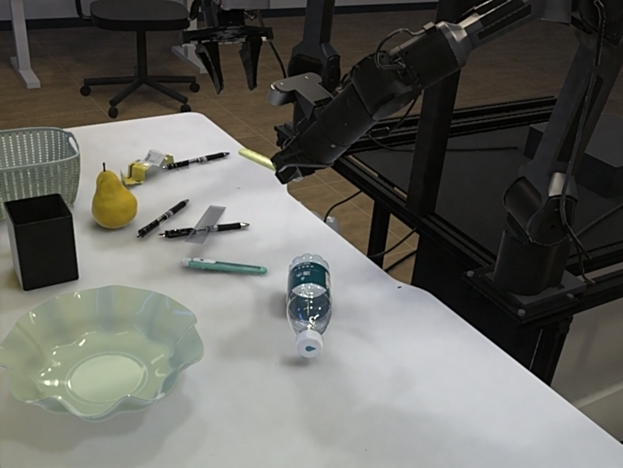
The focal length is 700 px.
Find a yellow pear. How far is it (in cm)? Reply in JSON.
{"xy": [114, 203], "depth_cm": 107.4}
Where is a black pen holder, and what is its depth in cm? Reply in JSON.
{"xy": [43, 238], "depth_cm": 91.7}
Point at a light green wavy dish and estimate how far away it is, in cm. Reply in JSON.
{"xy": [87, 368], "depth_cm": 81.5}
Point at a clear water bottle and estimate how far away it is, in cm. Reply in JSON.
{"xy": [305, 283], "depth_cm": 90.5}
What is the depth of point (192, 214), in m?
1.16
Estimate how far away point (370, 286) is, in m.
1.02
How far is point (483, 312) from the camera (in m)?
1.46
